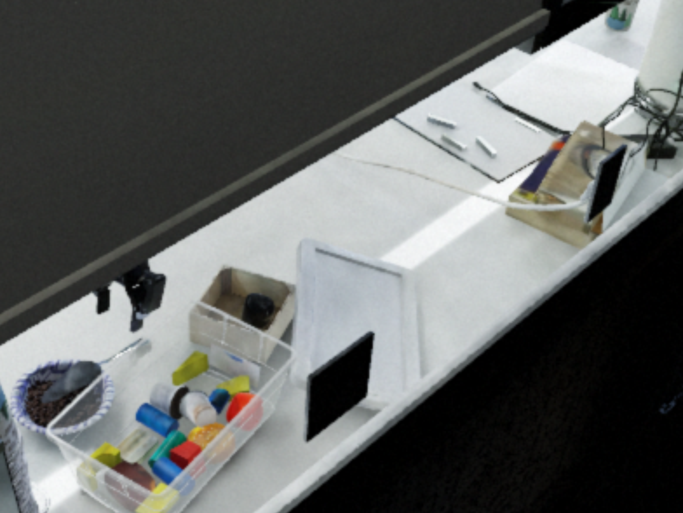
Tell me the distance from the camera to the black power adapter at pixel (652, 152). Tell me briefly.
2.27m or so.
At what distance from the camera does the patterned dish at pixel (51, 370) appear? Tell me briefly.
About 1.71m from the camera.
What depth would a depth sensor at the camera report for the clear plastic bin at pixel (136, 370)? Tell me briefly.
About 1.65m from the camera.
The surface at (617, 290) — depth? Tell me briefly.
It's 2.01m away.
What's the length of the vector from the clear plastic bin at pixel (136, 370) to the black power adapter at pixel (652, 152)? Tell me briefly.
About 1.17m, straight-line.
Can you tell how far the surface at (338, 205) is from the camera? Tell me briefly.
The depth is 2.11m.
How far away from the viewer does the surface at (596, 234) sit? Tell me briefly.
About 2.01m.
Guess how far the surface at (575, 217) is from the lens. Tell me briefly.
The camera is 2.00m from the surface at (575, 217).
